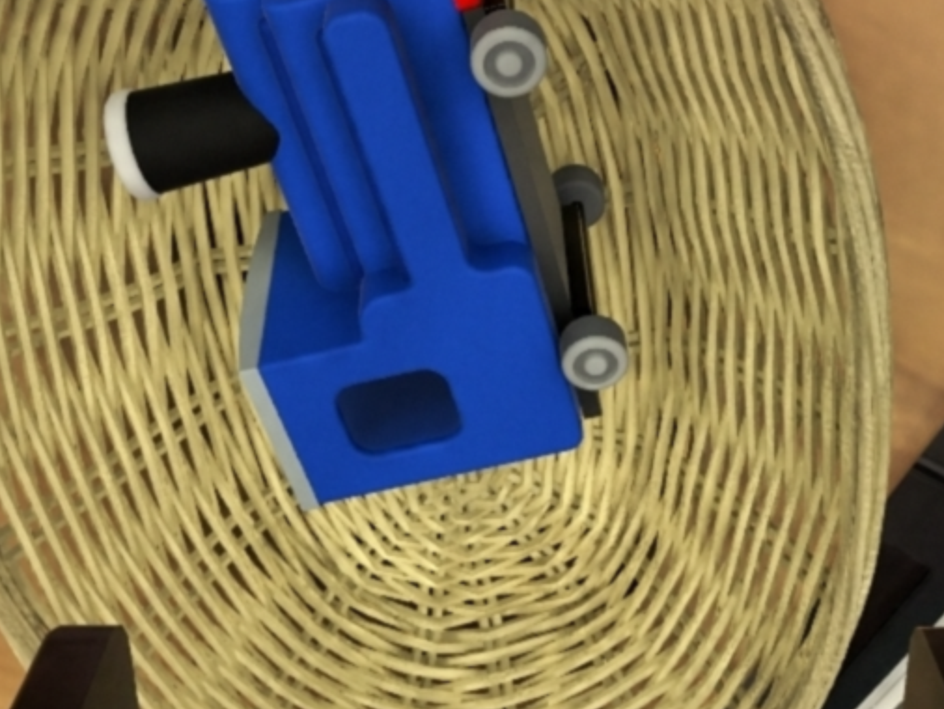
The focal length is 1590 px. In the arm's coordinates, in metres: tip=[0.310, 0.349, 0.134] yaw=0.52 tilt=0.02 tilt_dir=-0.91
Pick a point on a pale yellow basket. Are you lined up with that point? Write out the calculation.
Pale yellow basket: pixel (700, 13)
Spot straight below the gripper: (522, 267)
Error right in the picture ~ 0.030 m
Error up in the picture ~ 0.032 m
Picture right, in the arm's axes = (cos(yaw), sin(yaw)) = (cos(0.52), sin(0.52)) = (0.868, 0.497)
Picture up, in the arm's axes = (-sin(yaw), cos(yaw)) = (-0.497, 0.868)
Move = error right * picture right + error up * picture up = 0.030 * (0.868, 0.497) + 0.032 * (-0.497, 0.868) = (0.010, 0.043) m
Goal = tip + move = (0.310, 0.349) + (0.010, 0.043) = (0.320, 0.392) m
Distance to move = sqrt(0.010**2 + 0.043**2) = 0.044 m
Lined up (within 0.02 m)? 0.044 >= 0.02, so no
